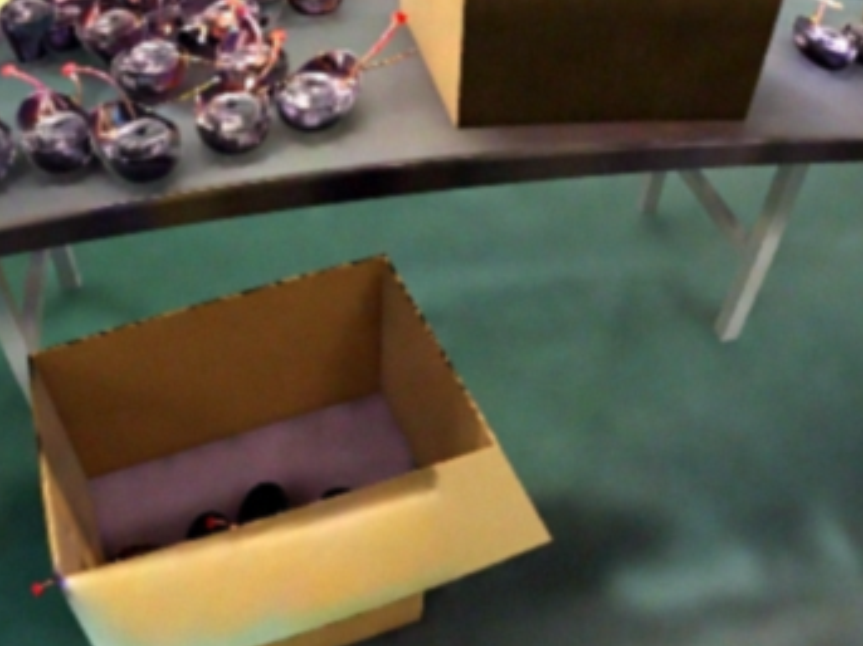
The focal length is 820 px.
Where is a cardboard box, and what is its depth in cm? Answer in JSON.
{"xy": [260, 360], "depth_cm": 104.8}
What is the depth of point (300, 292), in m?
0.987
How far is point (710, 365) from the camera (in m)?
1.592
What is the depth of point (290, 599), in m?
0.749
